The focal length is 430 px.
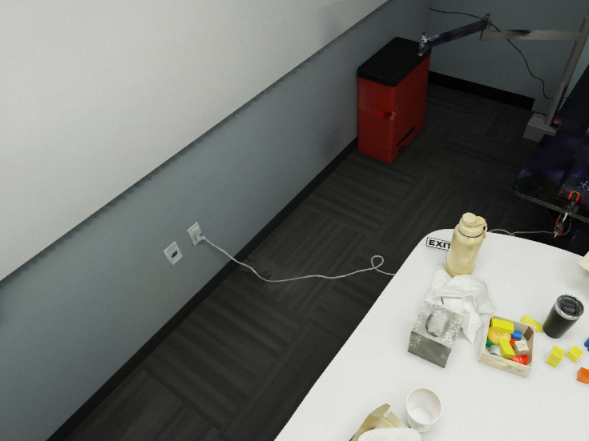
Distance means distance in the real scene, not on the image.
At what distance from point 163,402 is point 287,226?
110.2cm

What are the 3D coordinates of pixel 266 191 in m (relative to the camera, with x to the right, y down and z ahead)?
(-0.144, -0.154, 2.313)

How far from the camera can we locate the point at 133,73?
4.627ft

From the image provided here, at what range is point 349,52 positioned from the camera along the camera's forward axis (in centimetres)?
239.4

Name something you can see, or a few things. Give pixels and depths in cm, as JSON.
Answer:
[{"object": "small wooden box", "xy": [514, 369], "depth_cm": 111.6}, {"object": "tan water bottle", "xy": [461, 248], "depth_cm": 123.8}, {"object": "black tumbler", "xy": [554, 322], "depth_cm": 113.1}, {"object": "red bin", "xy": [383, 82], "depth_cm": 240.5}, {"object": "grey patterned tissue box", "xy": [429, 339], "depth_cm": 110.3}]

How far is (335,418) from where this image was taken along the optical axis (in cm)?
112.8

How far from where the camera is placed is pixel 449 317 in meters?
1.14

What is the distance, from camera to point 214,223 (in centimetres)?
208.4

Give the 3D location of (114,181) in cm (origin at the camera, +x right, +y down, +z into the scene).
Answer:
(-60.0, -13.2, 152.0)

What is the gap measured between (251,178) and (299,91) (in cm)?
50.1

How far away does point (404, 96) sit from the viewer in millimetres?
2547

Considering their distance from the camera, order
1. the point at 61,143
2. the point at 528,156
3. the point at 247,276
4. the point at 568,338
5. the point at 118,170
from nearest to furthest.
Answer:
the point at 568,338, the point at 61,143, the point at 118,170, the point at 247,276, the point at 528,156

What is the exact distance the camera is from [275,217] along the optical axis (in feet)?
8.13

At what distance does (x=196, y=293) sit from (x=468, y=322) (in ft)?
4.62

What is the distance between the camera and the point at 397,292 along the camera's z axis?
135.5 cm

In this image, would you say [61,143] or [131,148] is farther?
[131,148]

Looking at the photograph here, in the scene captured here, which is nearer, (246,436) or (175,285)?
(246,436)

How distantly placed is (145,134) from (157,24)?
35.8 centimetres
